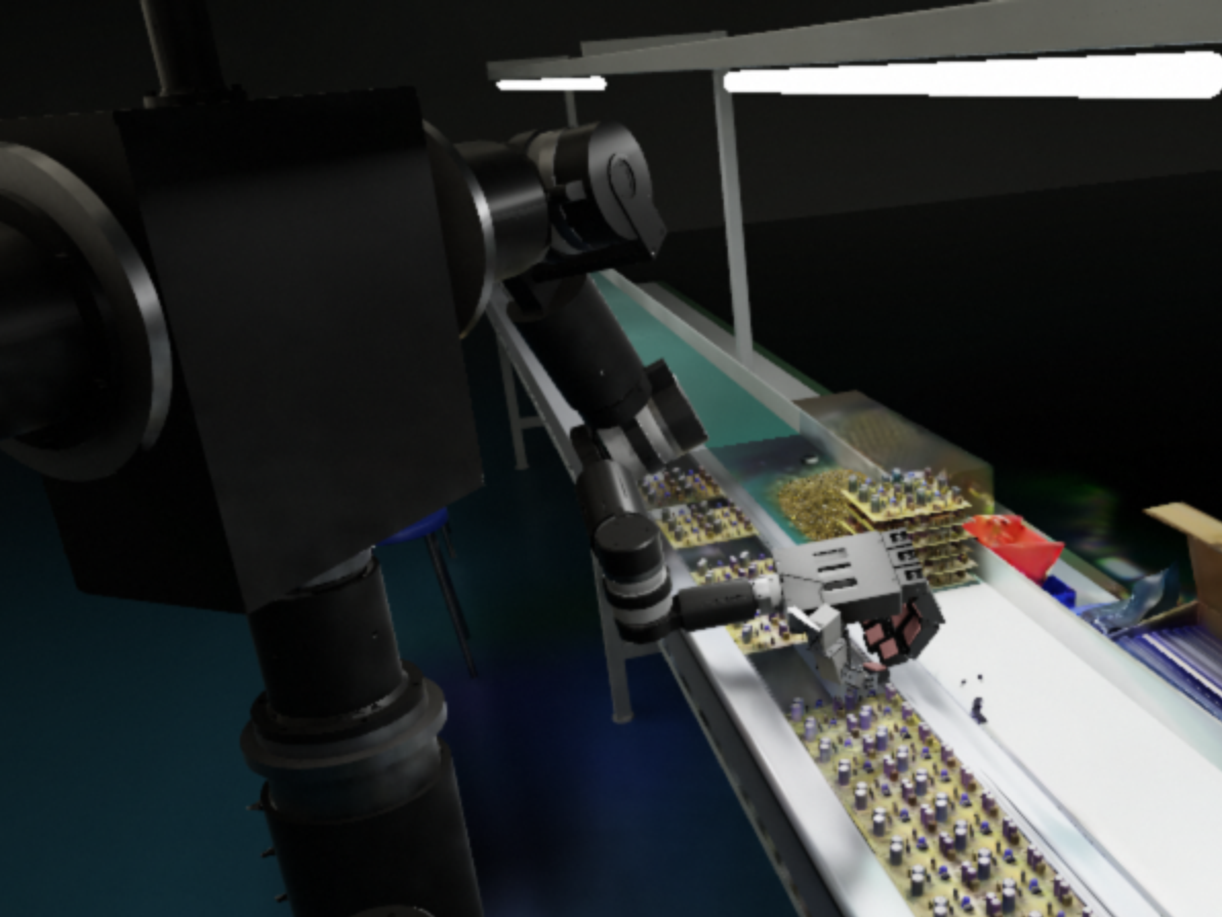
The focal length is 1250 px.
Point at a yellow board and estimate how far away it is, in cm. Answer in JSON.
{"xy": [716, 524], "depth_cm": 205.0}
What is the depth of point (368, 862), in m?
1.088
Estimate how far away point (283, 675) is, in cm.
104.5
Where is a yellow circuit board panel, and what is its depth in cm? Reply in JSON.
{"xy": [856, 737], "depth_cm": 141.6}
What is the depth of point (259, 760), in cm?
106.0
